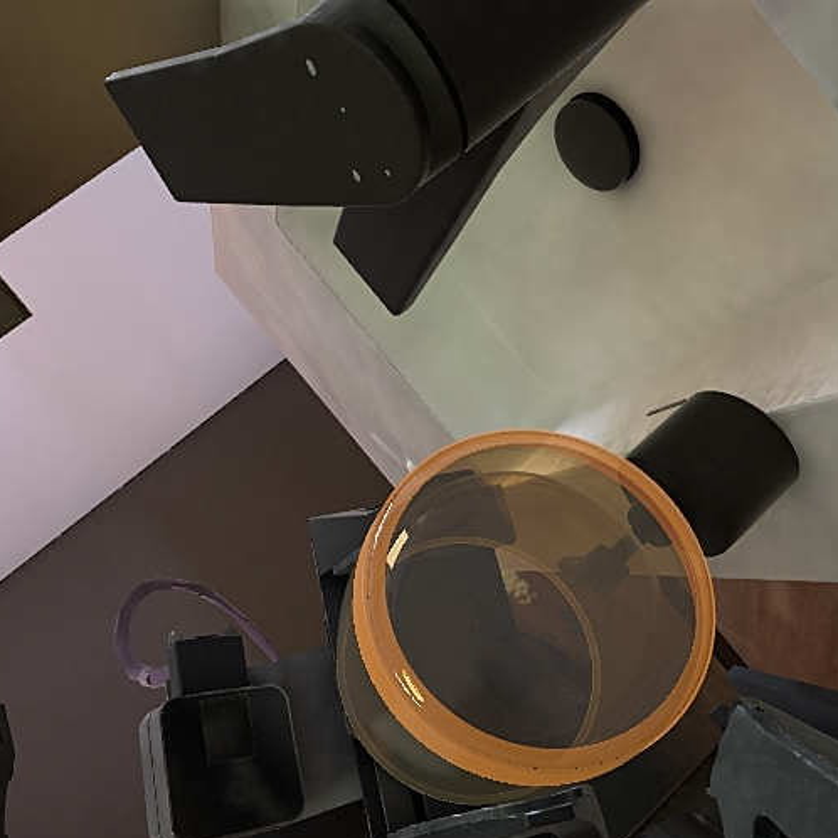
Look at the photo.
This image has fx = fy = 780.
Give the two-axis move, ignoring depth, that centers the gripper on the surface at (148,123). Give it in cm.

Roughly 6.0 centimeters to the left and 6.2 centimeters up.

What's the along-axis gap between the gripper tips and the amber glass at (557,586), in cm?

It's 4.0 centimeters.

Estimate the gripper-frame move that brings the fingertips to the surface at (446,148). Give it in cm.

I'd say 2.1 centimeters to the right, 6.0 centimeters up and 11.7 centimeters forward.

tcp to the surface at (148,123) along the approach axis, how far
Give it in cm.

Approx. 18.2 centimeters.

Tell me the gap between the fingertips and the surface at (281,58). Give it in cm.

Around 15.1 centimeters to the surface at (281,58).

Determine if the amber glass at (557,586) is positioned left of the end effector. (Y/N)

N

